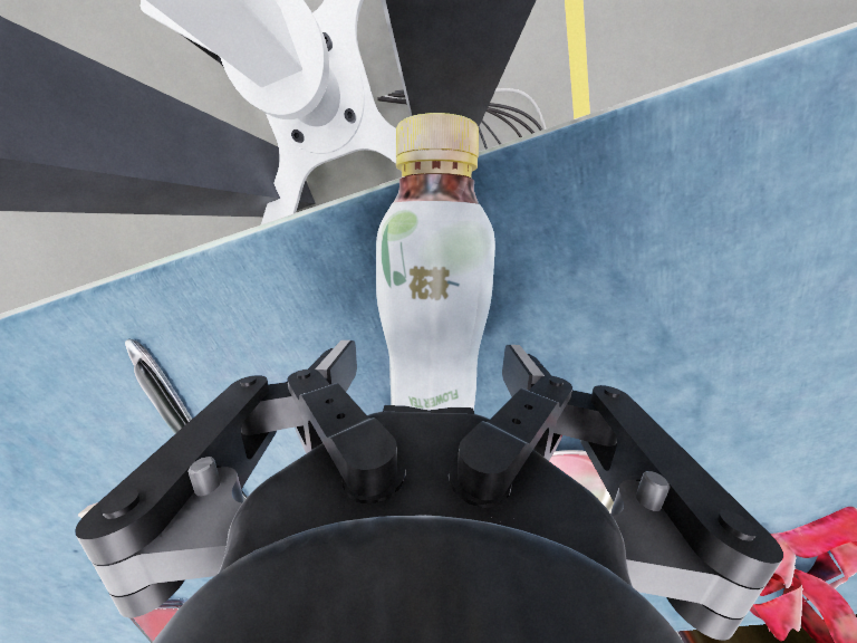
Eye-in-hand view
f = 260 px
(1) the spot at pixel 151,310 relative to the jaws, all three axes please
Reply in plain English.
Solution: 0.207 m left, 0.014 m up and 0.040 m forward in the gripper frame.
(2) What distance is the spot at pixel 86,493 from the robot's fingertips? Reply in plain English.
Solution: It's 0.406 m.
(3) Is the spot at pixel 414,107 found on the right side of the jaws from the camera's view?
Solution: no
(4) camera image wise should i go up or down to be aiming at the spot at pixel 414,107
Reply in plain English.
Solution: That's a move up.
(5) How far in front of the tool tip does the spot at pixel 414,107 sit along the gripper's axis, ignoring sideways offset? Reply in plain English.
Solution: Roughly 0.326 m.
